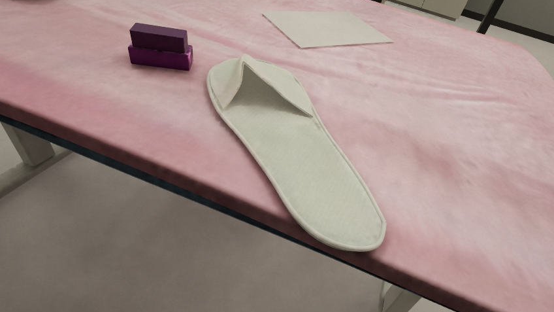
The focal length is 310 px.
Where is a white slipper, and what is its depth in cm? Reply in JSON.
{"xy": [256, 114], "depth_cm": 33.4}
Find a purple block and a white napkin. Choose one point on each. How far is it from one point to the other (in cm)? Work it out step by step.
Purple block: pixel (160, 48), depth ≈ 36.2 cm
White napkin: pixel (315, 34), depth ≈ 54.7 cm
Gap across the image ≈ 20.3 cm
Depth gap = 54.7 - 36.2 = 18.5 cm
Total distance = √(gap across the image² + depth gap²) = √(20.3² + 18.5²) = 27.5 cm
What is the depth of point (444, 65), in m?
0.565
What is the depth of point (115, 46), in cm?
39.1
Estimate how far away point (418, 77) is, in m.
0.505
